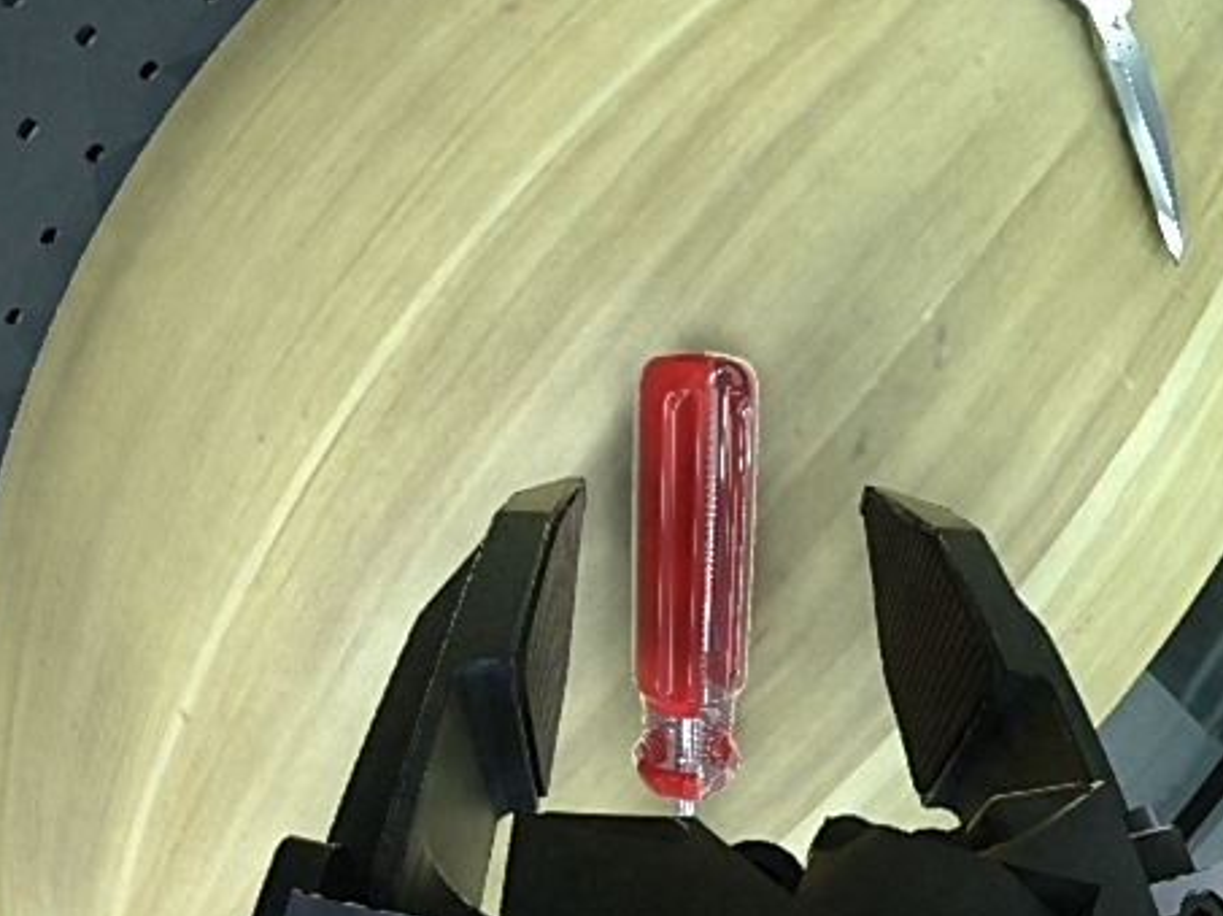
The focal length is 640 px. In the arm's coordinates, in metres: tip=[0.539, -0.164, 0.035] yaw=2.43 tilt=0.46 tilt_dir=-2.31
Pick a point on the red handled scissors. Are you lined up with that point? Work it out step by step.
Red handled scissors: pixel (1132, 87)
Going straight down, the gripper lands at: (711, 482)
Gap right in the picture ≈ 0.107 m
Gap up in the picture ≈ 0.108 m
Picture right, in the arm's axes = (cos(yaw), sin(yaw)) = (cos(2.43), sin(2.43)) = (-0.757, 0.653)
Picture up, in the arm's axes = (-sin(yaw), cos(yaw)) = (-0.653, -0.757)
Move = gap right × picture right + gap up × picture up = 0.107 × (-0.757, 0.653) + 0.108 × (-0.653, -0.757) = (-0.152, -0.012) m
New position = tip + move = (0.539, -0.164) + (-0.152, -0.012) = (0.387, -0.176) m
Distance to move = √((-0.152)² + (-0.012)²) = 0.152 m
Lined up (within 0.02 m)? 0.152 ≥ 0.02, so no
